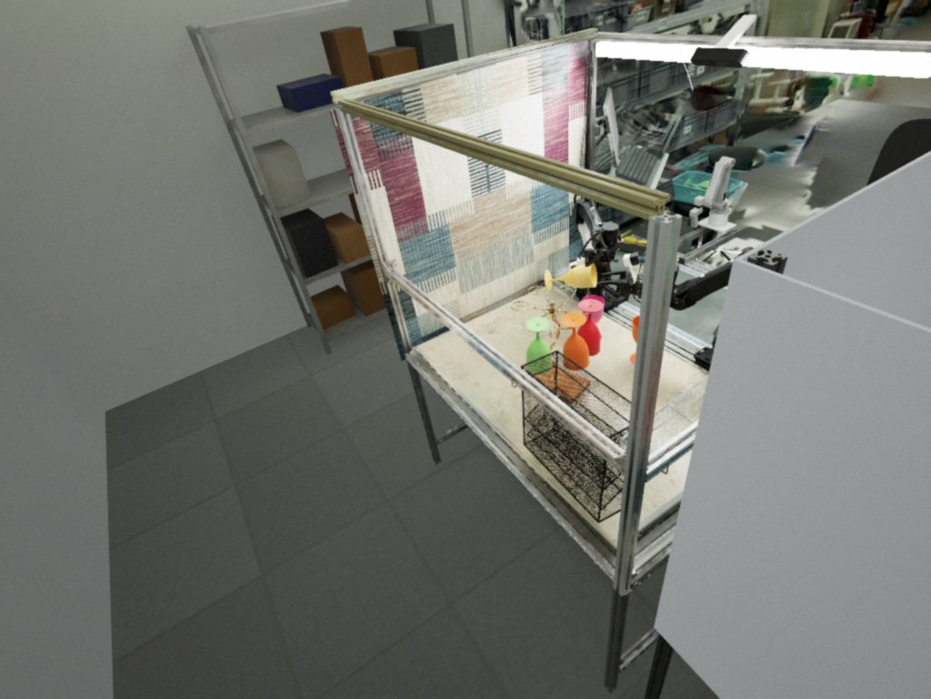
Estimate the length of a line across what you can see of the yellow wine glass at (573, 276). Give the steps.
Actual size ≈ 18.2 cm
Opposite edges: (544, 279), (597, 275)
Apparent size = √((597 − 544)² + (279 − 275)²) = 53 px
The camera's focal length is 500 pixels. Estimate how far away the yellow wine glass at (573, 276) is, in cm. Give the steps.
Depth = focal length × actual size / apparent size = 500 × 18.2 / 53 = 171.7 cm
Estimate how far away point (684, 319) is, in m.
1.944
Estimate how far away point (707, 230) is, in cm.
245.3
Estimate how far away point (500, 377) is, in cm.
182.9
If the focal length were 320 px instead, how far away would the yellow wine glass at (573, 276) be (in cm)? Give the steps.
Depth = focal length × actual size / apparent size = 320 × 18.2 / 53 = 109.9 cm
